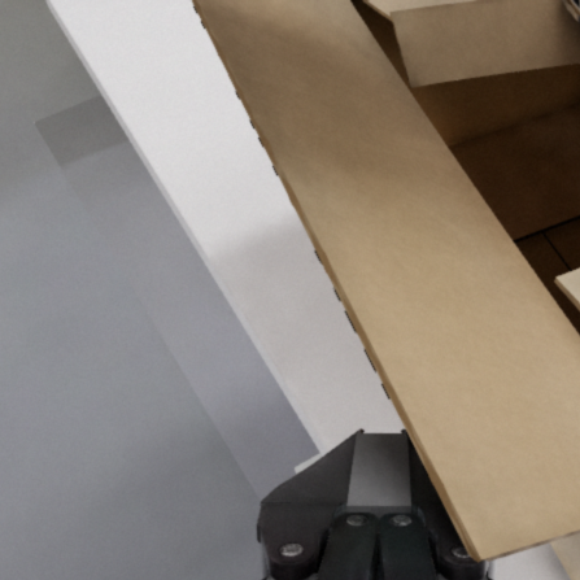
Operator: Whether the point at (296, 117) is to the gripper's right. True or false?
Robot: false
Operator: Whether the point at (286, 29) is to the gripper's right. True or false?
Robot: false
Operator: Whether the point at (193, 96) is to the gripper's right. True or false?
Robot: false
Operator: Looking through the gripper camera, what's the vertical distance between the gripper's aim line and the point at (286, 29)?
Robot: up by 112 mm
Operator: how far ahead along the gripper direction is the point at (193, 96)
Robot: 251 mm
Operator: Given the gripper's current pointing direction, how far ahead of the fingertips is the point at (296, 117)?
Robot: 32 mm
Operator: What depth would a depth sensor at the camera report for the point at (286, 29)?
Robot: 203 mm
